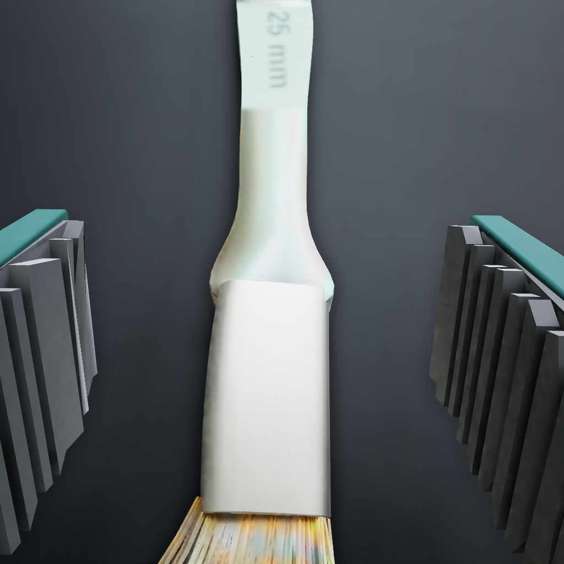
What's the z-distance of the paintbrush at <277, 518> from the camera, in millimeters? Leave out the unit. 87
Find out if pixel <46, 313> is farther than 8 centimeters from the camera nope
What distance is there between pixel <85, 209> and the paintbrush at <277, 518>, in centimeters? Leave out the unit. 7.6
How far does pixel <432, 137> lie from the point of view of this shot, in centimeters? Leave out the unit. 13.6
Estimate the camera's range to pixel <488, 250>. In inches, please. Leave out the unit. 2.6
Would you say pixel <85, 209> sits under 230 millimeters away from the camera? yep
